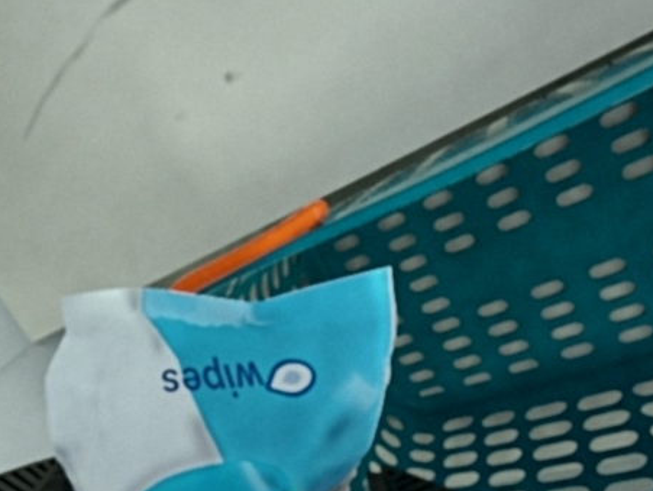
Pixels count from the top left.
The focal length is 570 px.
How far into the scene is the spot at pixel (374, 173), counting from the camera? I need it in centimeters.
42.9
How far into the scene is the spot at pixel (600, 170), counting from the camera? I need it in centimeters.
39.9
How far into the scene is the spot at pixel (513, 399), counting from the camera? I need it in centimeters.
44.9
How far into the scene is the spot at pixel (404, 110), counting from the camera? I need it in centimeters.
26.6
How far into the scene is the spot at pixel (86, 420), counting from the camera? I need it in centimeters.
12.8
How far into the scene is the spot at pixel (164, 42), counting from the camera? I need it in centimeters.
27.4
